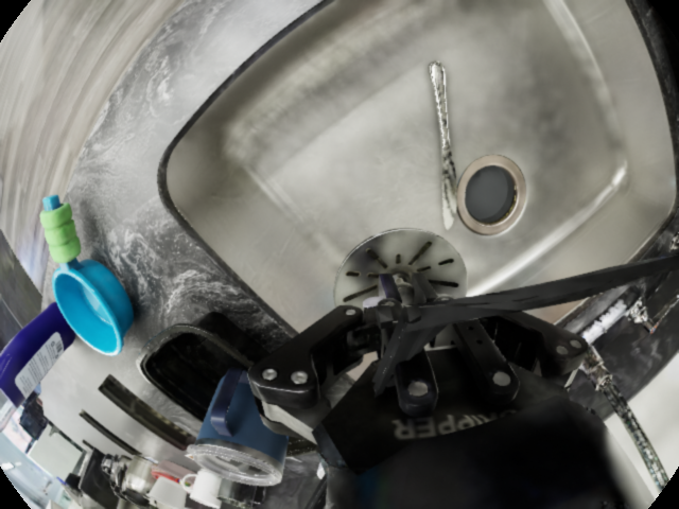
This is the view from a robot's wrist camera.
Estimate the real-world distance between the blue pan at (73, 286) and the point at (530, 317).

432 mm

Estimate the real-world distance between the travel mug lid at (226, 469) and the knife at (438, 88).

483 mm

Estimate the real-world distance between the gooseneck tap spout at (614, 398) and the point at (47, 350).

722 mm

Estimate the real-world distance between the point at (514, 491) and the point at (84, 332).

405 mm

